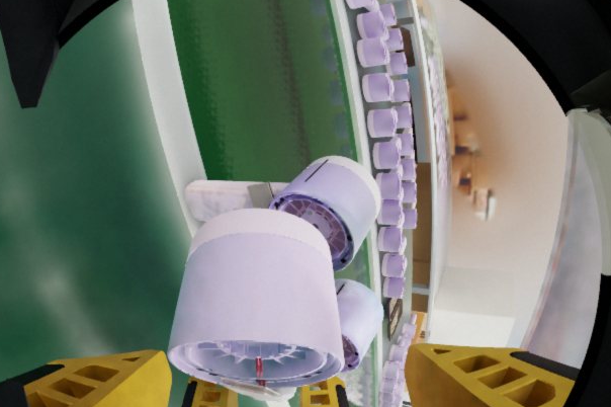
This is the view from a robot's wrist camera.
Q1. left or right of the gripper, the spot at pixel [335, 406]?
A1. Right.

Q2. Which side would I find the spot at pixel [326, 224] on relative to my fingers, left or right?
A2. Right.

Q3. Estimate the sideways and vertical offset of the spot at pixel [265, 184] from the gripper's line of sight.
A3. Left: 1.3 centimeters / up: 3.5 centimeters.

Q4. By how much, and which way, is the fan at [265, 344] off to the side of the gripper?
A4. Left: 0.9 centimeters.

Q5. Vertical offset of the spot at pixel [326, 224] w.r.t. gripper axis, end-effector frame.
A5. Up: 1.2 centimeters.

